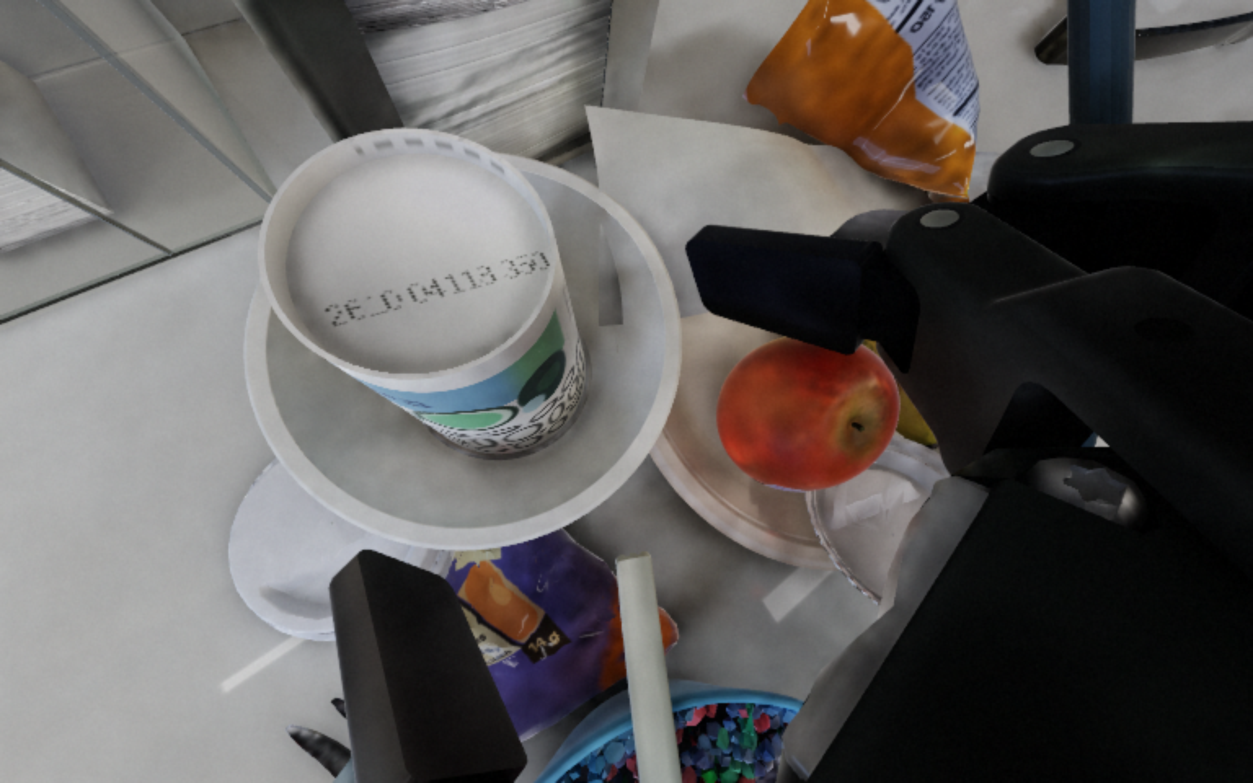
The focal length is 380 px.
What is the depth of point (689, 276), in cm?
18.1
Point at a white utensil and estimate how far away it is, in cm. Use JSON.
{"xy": [638, 602], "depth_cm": 10.9}
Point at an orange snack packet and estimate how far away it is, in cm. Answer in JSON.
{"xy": [868, 98], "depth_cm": 19.7}
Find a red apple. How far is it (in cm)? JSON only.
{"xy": [796, 423], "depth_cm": 14.1}
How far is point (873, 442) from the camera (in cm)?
14.8
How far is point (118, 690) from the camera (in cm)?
14.8
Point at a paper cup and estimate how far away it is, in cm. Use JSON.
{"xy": [487, 297], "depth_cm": 8.9}
